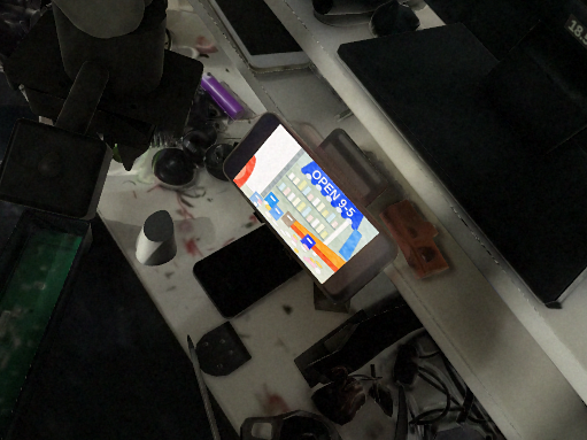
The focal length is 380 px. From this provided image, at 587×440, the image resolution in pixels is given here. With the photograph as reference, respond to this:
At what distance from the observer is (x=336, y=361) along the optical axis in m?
0.368

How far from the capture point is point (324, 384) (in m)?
0.375

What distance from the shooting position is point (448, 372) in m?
0.432

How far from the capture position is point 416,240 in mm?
330

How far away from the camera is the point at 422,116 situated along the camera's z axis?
0.267 metres

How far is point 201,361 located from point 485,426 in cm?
31.5

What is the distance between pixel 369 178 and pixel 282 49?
0.188 m

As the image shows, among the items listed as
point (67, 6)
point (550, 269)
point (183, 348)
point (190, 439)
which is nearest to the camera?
point (67, 6)

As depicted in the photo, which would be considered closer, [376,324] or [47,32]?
[47,32]

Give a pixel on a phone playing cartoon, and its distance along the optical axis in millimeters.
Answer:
[311, 228], 327 millimeters

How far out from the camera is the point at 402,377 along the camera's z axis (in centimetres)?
39.2

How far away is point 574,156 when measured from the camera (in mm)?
317

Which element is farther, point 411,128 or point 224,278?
point 224,278

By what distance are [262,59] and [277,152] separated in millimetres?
119

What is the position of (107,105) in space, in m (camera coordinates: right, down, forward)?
(-0.111, -0.069, 0.232)

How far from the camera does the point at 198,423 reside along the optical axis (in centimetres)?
32.3

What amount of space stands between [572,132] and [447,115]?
0.092m

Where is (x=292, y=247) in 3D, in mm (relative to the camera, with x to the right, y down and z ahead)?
(-1, 24, 337)
